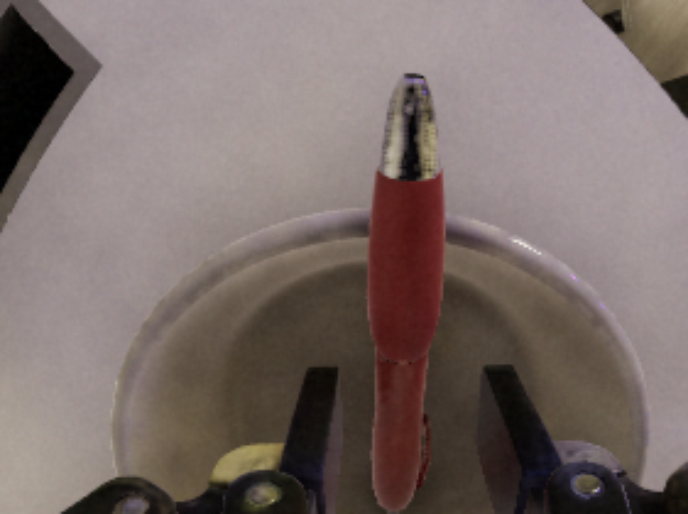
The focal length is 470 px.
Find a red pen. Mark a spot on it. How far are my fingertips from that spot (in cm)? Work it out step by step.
Where the fingertips would meet: at (409, 401), depth ~ 10.5 cm
Red pen: at (397, 466), depth ~ 11.1 cm
Ahead = object depth - fingertip depth = 11.1 - 10.5 = 0.6 cm
Right of the fingertips ~ -0.2 cm
Down from the fingertips ~ 2.0 cm
Total distance = sqrt(ahead**2 + right**2 + down**2) = sqrt(0.6**2 + (-0.2)**2 + 2.0**2) = 2.1 cm
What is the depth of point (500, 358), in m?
0.14
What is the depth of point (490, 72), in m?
0.14
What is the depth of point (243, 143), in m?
0.14
